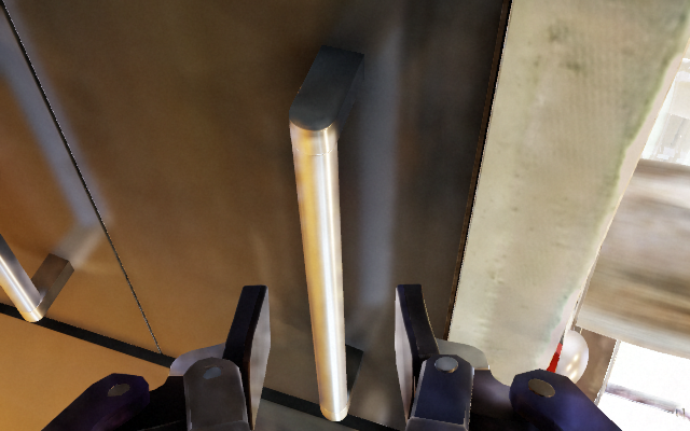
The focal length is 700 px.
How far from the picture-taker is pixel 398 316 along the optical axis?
7.43 inches

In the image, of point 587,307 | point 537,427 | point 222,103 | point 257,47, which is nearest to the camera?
point 537,427

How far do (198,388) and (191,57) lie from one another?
0.11m

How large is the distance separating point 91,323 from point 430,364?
0.979 ft

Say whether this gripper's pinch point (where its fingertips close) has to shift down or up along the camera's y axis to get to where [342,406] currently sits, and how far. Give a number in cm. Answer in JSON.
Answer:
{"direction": "down", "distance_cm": 5.1}

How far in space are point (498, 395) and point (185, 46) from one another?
0.440 feet

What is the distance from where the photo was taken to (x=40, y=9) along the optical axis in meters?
0.22

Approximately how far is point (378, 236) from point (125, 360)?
9.13 inches

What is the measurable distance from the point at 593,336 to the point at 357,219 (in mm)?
362

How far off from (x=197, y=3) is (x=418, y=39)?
0.06 metres

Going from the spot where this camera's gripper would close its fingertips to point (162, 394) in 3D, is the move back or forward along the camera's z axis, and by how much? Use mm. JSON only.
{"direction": "back", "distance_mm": 45}

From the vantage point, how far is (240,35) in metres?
0.20

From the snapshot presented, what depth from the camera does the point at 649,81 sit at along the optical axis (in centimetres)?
14.5

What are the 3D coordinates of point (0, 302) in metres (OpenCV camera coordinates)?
(-0.209, 0.053, 0.424)

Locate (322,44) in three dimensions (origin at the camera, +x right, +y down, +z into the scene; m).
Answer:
(-0.006, -0.047, 0.192)

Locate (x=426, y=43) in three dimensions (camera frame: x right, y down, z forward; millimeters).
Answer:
(21, -44, 180)

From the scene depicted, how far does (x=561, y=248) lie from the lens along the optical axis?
0.19m

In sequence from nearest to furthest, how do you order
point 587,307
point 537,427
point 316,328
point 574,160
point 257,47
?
1. point 537,427
2. point 574,160
3. point 257,47
4. point 316,328
5. point 587,307

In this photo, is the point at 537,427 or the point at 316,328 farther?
the point at 316,328

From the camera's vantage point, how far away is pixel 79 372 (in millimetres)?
459

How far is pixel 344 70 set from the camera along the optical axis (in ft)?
0.60

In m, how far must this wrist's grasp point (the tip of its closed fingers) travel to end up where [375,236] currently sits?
0.06

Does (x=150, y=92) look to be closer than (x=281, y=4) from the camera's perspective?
No

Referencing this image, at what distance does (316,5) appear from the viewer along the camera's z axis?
0.599ft

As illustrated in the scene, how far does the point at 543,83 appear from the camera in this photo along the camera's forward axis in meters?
0.15

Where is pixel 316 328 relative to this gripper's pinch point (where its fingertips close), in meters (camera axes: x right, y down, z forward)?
(-0.006, 0.011, 0.044)

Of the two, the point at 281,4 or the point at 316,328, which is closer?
the point at 281,4
